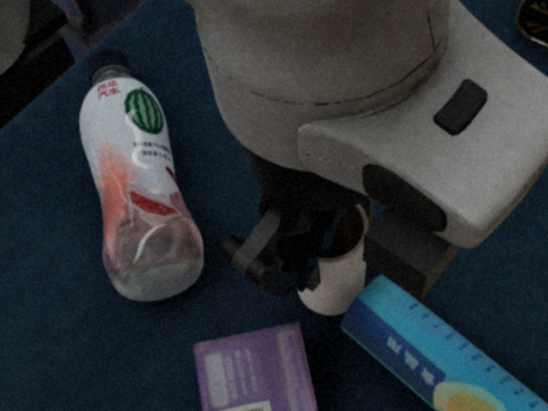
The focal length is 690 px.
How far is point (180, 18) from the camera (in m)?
0.643
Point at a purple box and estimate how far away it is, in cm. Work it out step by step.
Pixel: (234, 378)
Edges: (202, 410), (312, 389)
Size in pixels = sqrt((312 - 202)^2 + (410 - 389)^2) = 112 px
True size ≈ 6.6 cm
Distance from the camera = focal length * true size / size in pixels = 690 * 6.6 / 112 = 40.7 cm
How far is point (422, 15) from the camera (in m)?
0.210
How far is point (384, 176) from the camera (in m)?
0.227
